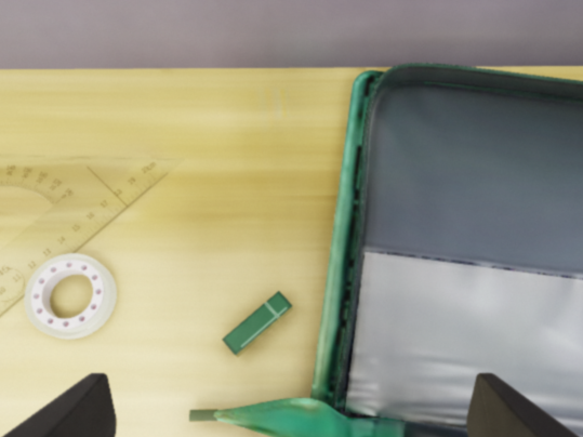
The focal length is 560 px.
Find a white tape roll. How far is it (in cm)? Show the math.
Pixel: (61, 264)
Edges: (38, 328), (102, 265)
Span in the image = √((102 − 38)² + (328 − 265)²) = 90 px
Physical span ≈ 4.4 cm
Distance = focal length × physical span ÷ span in the image = 560 × 4.4 ÷ 90 = 27.4 cm
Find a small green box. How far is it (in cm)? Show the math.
Pixel: (242, 342)
Edges: (229, 348), (286, 299)
Span in the image = √((286 − 229)² + (348 − 299)²) = 75 px
Physical span ≈ 3.8 cm
Distance = focal length × physical span ÷ span in the image = 560 × 3.8 ÷ 75 = 28.4 cm
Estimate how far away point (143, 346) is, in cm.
29.5
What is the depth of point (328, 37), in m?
0.320
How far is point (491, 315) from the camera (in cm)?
27.8
